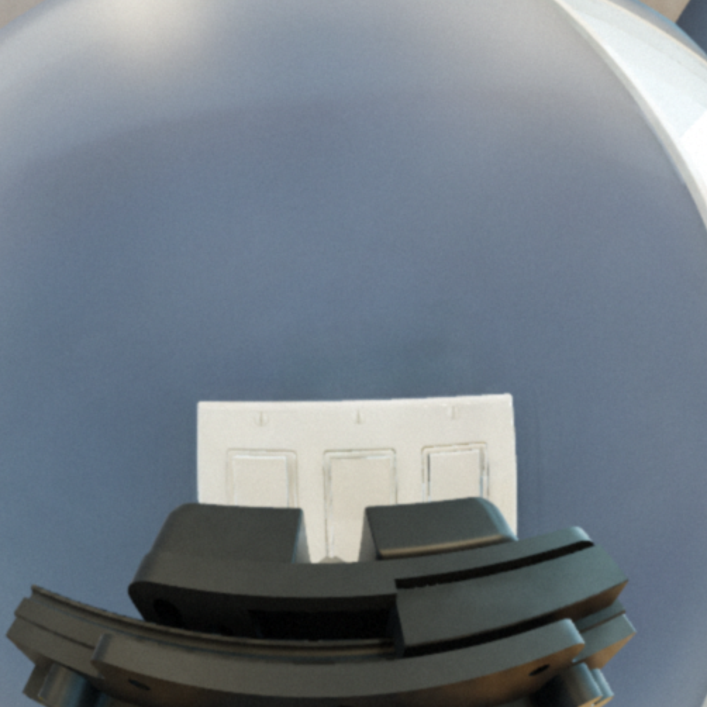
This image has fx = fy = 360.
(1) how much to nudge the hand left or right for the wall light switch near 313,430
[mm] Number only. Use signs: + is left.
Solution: 6
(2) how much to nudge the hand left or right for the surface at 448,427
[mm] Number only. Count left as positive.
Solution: -58
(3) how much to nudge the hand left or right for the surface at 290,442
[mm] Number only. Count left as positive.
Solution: 17
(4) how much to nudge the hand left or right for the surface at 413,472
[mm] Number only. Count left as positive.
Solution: -40
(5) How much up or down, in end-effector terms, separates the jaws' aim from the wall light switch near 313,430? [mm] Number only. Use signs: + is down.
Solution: -47
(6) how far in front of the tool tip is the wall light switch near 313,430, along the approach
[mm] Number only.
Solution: 40
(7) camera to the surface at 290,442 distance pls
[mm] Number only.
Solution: 161
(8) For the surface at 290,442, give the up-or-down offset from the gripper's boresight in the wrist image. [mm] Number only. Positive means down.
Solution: -42
